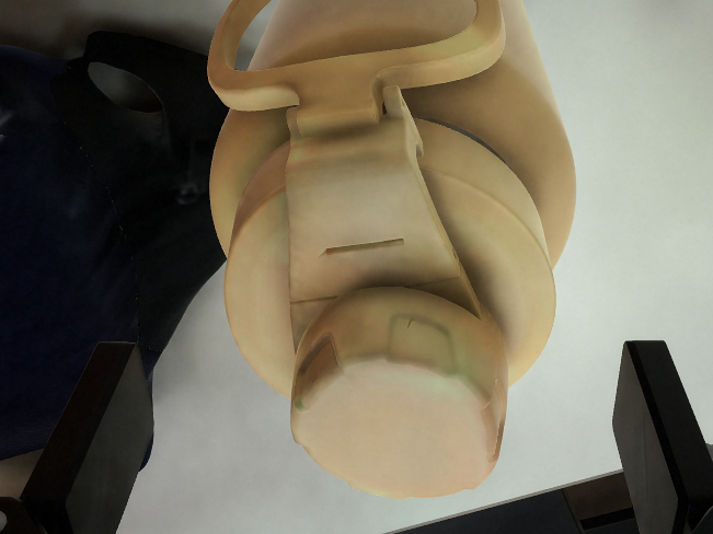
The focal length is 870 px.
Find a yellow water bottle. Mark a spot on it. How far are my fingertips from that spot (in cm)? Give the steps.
Where the fingertips would meet: pixel (385, 335), depth ≈ 17.1 cm
Yellow water bottle: pixel (424, 183), depth ≈ 16.2 cm
Ahead = object depth − fingertip depth = 16.2 − 17.1 = -0.9 cm
Right of the fingertips ≈ 0.8 cm
Down from the fingertips ≈ -3.0 cm
Total distance = √(ahead² + right² + down²) = √((-0.9)² + 0.8² + (-3.0)²) = 3.2 cm
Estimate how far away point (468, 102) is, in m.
0.191
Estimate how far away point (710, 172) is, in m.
0.432
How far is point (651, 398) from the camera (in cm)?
14.0
